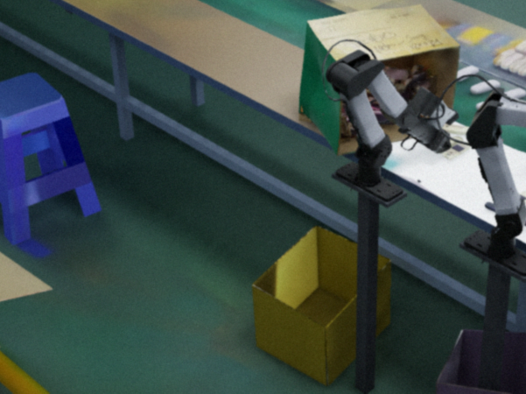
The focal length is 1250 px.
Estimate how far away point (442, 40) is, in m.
3.546
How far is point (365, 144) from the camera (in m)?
3.359
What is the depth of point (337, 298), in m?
4.236
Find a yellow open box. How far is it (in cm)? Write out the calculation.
Location: (303, 305)
Edges: (304, 234), (304, 373)
Size in pixels = 373 - 234 = 139 px
Real size: about 46.4 cm
Distance from the camera = focal length * real size / size in pixels = 1250 * 46.4 / 139 = 417.3 cm
